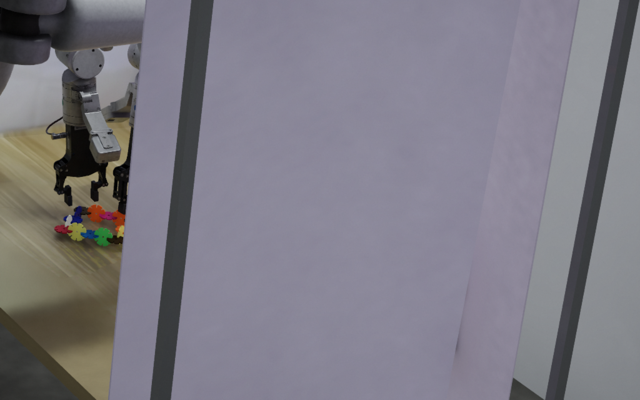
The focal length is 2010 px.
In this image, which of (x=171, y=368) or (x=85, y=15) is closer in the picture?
(x=171, y=368)

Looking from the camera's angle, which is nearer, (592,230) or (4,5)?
(4,5)

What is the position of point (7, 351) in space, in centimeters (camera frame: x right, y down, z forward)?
(-71.3, 34.6, 458.3)

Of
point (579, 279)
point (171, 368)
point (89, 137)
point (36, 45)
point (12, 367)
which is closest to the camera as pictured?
point (171, 368)

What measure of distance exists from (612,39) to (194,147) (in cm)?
71.1

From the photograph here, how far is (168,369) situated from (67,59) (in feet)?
2.699

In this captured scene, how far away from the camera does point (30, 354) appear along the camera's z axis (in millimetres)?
4583

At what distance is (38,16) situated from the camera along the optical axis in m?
2.852

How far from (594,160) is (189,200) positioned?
0.705 meters

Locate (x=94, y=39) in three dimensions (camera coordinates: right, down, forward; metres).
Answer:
(-0.327, -0.233, 2.903)

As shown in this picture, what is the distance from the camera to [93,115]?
3.322 meters

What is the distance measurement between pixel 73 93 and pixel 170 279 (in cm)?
81.9

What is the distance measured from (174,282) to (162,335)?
0.079m

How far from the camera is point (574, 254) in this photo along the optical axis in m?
3.039

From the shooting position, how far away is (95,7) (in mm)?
2887

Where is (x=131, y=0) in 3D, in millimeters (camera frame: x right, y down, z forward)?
(-276, -291, 2937)

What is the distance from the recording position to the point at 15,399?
4.377 m

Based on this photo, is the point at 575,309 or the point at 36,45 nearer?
the point at 36,45

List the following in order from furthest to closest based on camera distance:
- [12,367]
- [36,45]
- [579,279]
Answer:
1. [12,367]
2. [579,279]
3. [36,45]

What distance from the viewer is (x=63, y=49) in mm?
2901

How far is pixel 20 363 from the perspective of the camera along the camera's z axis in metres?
4.537

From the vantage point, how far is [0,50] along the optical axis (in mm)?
2834

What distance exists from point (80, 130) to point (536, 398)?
1.694 m
